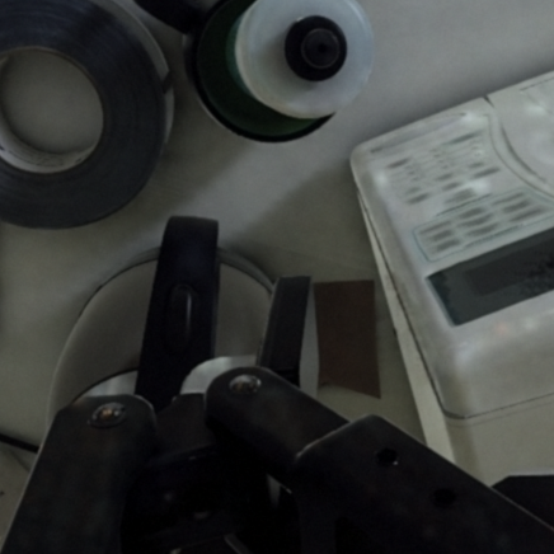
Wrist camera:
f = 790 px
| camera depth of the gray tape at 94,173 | 51.4cm |
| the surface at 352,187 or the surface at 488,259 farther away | The surface at 352,187 |
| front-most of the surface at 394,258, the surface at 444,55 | The surface at 394,258 |
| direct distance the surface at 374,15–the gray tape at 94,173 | 21.2cm |
